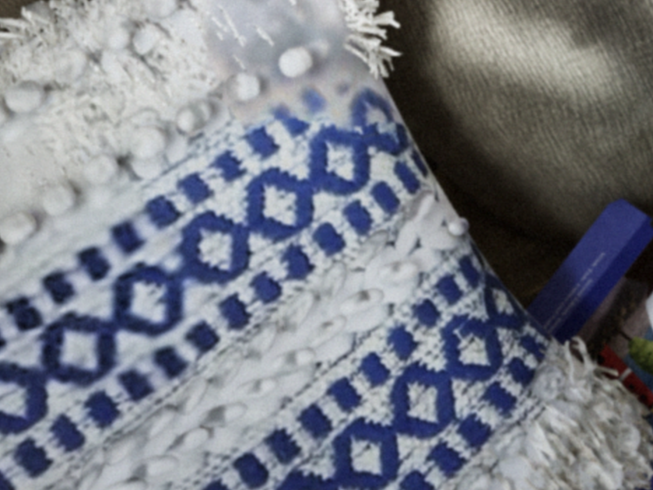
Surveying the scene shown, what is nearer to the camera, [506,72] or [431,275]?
[431,275]

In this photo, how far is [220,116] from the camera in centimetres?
56.8

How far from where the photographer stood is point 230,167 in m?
0.571

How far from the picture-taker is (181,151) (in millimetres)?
564

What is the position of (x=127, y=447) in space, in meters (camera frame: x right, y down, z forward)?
(-0.102, 0.104, 0.554)

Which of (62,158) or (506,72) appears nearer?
(62,158)

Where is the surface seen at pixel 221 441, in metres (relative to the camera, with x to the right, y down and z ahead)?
(-0.055, 0.103, 0.563)

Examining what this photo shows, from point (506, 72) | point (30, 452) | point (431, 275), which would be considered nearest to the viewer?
point (30, 452)

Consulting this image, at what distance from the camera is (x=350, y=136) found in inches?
23.24

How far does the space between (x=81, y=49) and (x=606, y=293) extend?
0.358 metres

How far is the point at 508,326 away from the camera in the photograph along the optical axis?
60.7 cm

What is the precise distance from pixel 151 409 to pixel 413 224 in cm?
17.3

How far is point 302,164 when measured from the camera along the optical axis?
1.905 ft

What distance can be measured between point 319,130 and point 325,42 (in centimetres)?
4.8

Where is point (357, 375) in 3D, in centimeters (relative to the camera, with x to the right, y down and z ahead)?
(1.7, 7.0, 57.9)

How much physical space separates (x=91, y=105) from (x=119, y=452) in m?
0.179

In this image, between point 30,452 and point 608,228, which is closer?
point 30,452

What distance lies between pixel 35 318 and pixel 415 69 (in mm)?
282

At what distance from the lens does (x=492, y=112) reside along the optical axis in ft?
2.225

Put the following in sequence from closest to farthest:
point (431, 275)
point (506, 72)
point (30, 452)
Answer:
point (30, 452)
point (431, 275)
point (506, 72)

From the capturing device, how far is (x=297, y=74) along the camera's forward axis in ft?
1.869

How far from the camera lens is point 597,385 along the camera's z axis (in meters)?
0.617

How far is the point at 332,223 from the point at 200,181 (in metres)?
0.074
